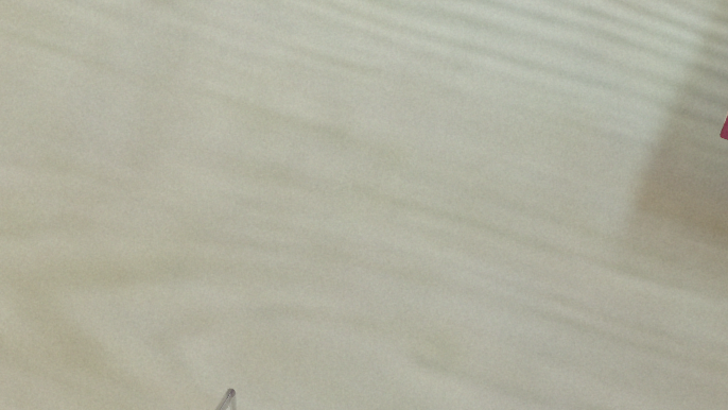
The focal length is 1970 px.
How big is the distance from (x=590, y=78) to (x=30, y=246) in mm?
152

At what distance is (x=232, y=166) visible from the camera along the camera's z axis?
505 millimetres

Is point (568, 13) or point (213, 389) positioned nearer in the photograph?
point (213, 389)

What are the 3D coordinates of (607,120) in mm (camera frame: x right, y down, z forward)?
(64, -22, 514)

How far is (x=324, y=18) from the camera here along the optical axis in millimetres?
519

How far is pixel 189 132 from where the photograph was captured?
507 millimetres

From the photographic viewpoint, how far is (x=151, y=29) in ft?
1.691

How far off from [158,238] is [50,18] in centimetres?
6.7

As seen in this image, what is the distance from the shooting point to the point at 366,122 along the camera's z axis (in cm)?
51.1

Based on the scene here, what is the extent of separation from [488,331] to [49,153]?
0.397 ft

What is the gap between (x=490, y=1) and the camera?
52.2 centimetres

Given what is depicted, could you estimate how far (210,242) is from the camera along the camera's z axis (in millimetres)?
499

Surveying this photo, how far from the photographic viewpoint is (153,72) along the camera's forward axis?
512mm

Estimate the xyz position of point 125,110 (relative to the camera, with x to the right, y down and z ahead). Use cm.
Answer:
(-6.2, -2.4, 50.8)

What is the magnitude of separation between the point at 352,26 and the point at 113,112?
0.067 m

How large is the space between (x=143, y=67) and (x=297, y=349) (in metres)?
0.085

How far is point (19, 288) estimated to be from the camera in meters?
0.493

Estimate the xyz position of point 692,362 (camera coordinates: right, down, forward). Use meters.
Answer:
(0.082, 0.040, 0.496)

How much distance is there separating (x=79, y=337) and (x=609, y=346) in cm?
13.3
